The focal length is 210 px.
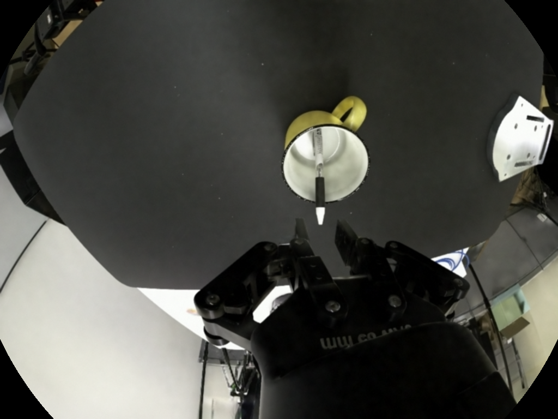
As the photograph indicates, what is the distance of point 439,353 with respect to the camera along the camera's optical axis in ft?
0.089

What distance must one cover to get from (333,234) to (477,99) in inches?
14.79

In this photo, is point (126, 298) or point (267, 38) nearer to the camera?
point (267, 38)

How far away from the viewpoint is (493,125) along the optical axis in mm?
220

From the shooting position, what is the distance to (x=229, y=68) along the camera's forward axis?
22.0cm

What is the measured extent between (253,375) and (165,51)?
1.428 m

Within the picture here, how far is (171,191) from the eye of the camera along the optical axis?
1.124 ft

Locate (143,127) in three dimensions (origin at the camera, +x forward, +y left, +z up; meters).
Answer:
(0.265, 0.210, 0.126)

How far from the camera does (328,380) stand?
1.26 inches

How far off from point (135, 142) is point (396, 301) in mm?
380

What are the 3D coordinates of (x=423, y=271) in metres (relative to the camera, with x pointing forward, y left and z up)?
(0.093, -0.079, -0.034)

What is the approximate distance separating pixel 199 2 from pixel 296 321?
32.3cm

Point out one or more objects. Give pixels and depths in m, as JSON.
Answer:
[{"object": "silver metal plate", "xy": [504, 147], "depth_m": 0.228}]

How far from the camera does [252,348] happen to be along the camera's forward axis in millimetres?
62

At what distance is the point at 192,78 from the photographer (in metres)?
0.225

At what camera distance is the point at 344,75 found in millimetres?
222

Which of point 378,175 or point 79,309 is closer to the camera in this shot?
point 378,175

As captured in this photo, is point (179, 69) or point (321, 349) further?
point (179, 69)
